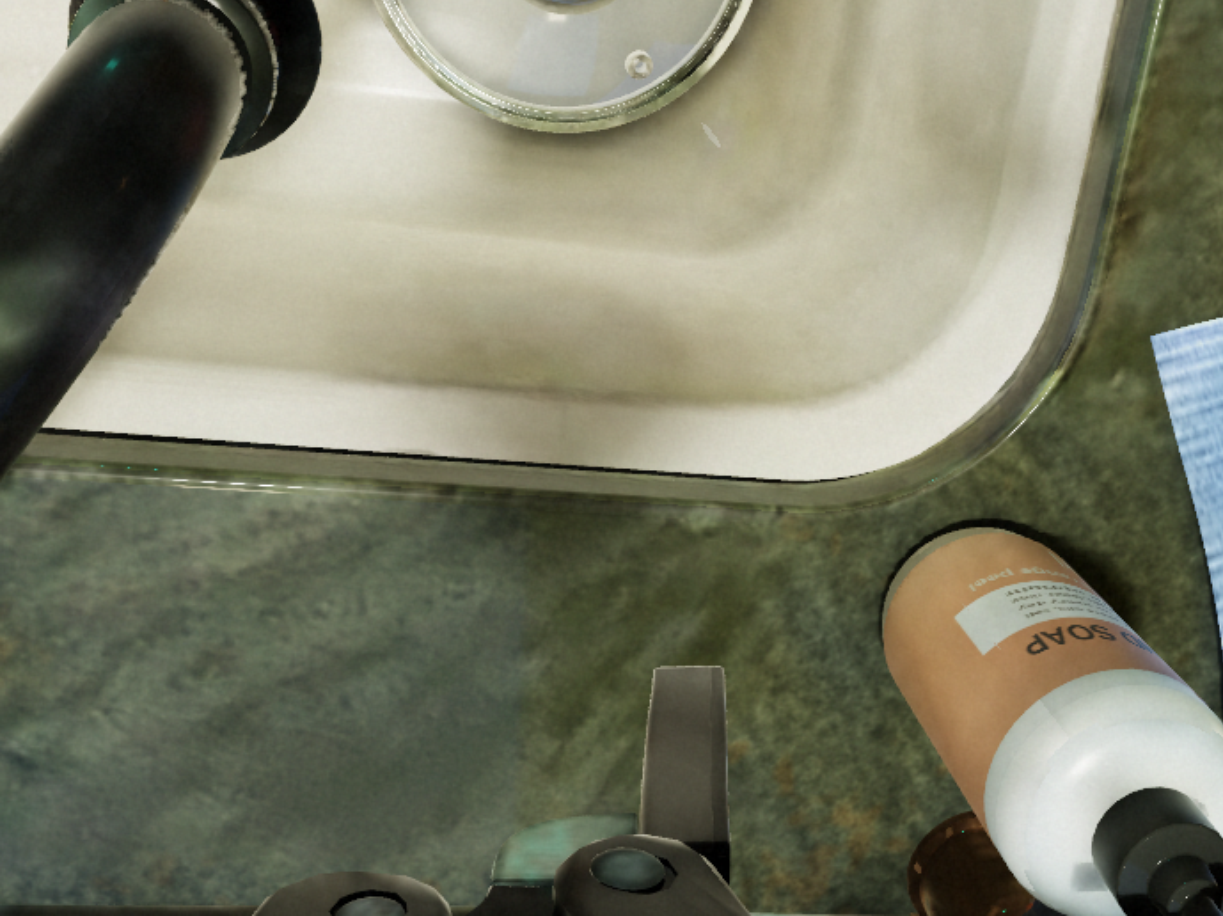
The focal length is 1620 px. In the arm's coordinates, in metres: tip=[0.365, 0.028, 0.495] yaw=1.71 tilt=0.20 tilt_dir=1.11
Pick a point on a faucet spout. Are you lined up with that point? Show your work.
Faucet spout: pixel (153, 57)
Where the gripper would land: (552, 59)
Offset right in the picture ≈ -0.085 m
Offset up in the picture ≈ 0.064 m
Picture right, in the arm's axes = (cos(yaw), sin(yaw)) = (cos(1.71), sin(1.71)) = (-0.139, 0.990)
Picture up, in the arm's axes = (-sin(yaw), cos(yaw)) = (-0.990, -0.139)
Move = offset right × picture right + offset up × picture up = -0.085 × (-0.139, 0.990) + 0.064 × (-0.990, -0.139) = (-0.052, -0.093) m
New position = tip + move = (0.365, 0.028) + (-0.052, -0.093) = (0.313, -0.065) m
Distance to move = √((-0.052)² + (-0.093)²) = 0.107 m
Lined up (within 0.02 m)? 0.107 ≥ 0.02, so no
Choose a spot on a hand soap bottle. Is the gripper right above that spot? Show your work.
Hand soap bottle: pixel (1069, 714)
Where the gripper would land: (552, 59)
Offset right in the picture ≈ 0.095 m
Offset up in the picture ≈ -0.115 m
Picture right, in the arm's axes = (cos(yaw), sin(yaw)) = (cos(1.71), sin(1.71)) = (-0.139, 0.990)
Picture up, in the arm's axes = (-sin(yaw), cos(yaw)) = (-0.990, -0.139)
Move = offset right × picture right + offset up × picture up = 0.095 × (-0.139, 0.990) + (-0.115) × (-0.990, -0.139) = (0.101, 0.110) m
New position = tip + move = (0.365, 0.028) + (0.101, 0.110) = (0.466, 0.138) m
Distance to move = √(0.101² + 0.110²) = 0.149 m
Lined up (within 0.02 m)? 0.149 ≥ 0.02, so no
